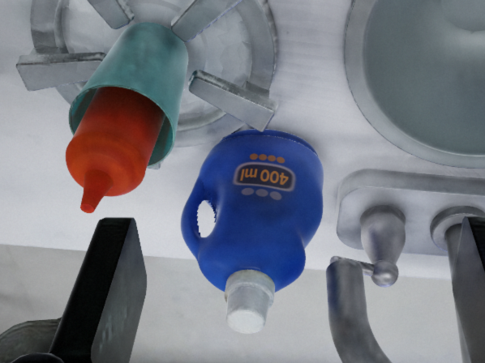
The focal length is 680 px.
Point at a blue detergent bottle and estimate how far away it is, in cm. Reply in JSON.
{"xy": [253, 229], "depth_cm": 34.6}
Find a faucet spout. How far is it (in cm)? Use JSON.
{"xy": [361, 360], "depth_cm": 31.3}
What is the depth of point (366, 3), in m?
0.347
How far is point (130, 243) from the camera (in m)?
0.140
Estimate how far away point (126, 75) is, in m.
0.304
